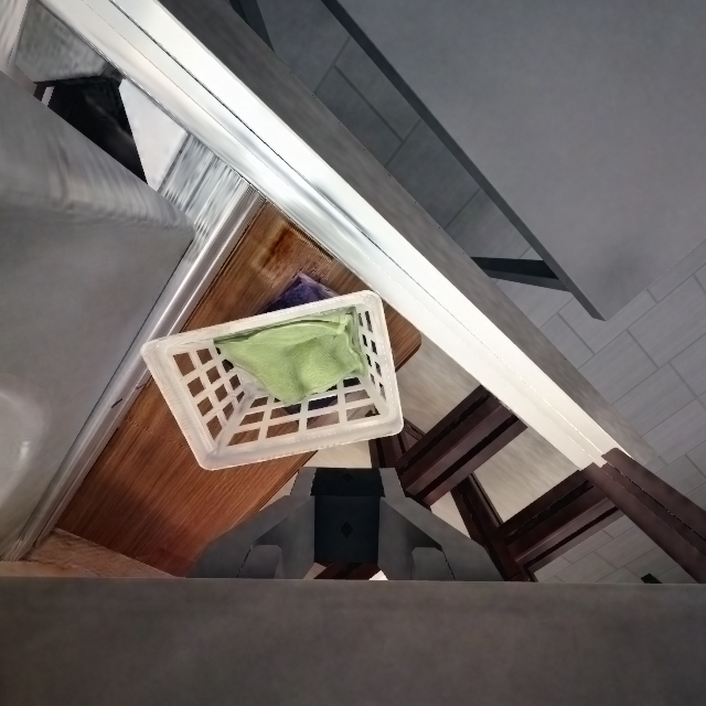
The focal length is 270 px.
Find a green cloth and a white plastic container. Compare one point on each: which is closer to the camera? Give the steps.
Green cloth: at (280, 368), depth ~ 22.1 cm
White plastic container: at (156, 360), depth ~ 16.8 cm
Depths: 16.8 < 22.1
Answer: white plastic container
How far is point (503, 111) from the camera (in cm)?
29.0
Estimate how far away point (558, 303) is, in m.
1.13
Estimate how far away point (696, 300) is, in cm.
114.3
